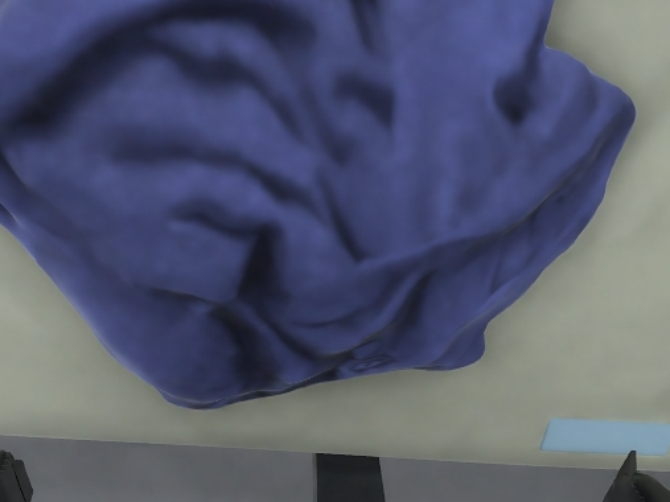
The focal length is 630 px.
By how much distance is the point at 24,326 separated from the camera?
0.32 m

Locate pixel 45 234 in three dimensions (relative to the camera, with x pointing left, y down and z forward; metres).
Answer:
(0.114, -0.006, 0.242)

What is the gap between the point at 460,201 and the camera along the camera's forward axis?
228 millimetres

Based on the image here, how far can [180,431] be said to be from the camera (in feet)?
1.14

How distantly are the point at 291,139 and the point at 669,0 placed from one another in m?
0.17

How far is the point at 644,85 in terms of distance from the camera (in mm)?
279

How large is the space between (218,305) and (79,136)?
74 millimetres

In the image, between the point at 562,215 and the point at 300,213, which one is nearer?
the point at 300,213

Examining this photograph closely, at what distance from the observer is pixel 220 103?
0.20 meters

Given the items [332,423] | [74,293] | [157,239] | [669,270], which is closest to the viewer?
[157,239]

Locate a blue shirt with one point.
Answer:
(270,214)

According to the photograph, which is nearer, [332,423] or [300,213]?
[300,213]

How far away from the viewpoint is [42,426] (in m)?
0.34

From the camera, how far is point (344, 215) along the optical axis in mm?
221

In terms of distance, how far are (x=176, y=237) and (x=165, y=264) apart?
10mm

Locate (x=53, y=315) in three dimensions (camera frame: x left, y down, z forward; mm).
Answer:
(144, 33, 313)

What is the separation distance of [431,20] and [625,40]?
0.10 metres

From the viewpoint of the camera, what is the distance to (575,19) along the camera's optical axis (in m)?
0.27
